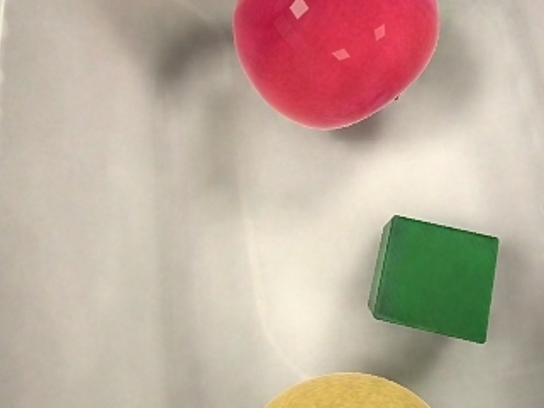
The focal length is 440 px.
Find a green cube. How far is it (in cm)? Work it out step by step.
Location: (439, 263)
Opposite edges: (376, 265), (492, 291)
Span in the image = sqrt((492 - 376)^2 + (291 - 265)^2) = 119 px
Real span: about 4.2 cm
Distance from the camera = focal length * real span / span in the image = 440 * 4.2 / 119 = 15.5 cm
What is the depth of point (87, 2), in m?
0.171
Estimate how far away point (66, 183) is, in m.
0.147
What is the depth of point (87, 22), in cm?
17.1
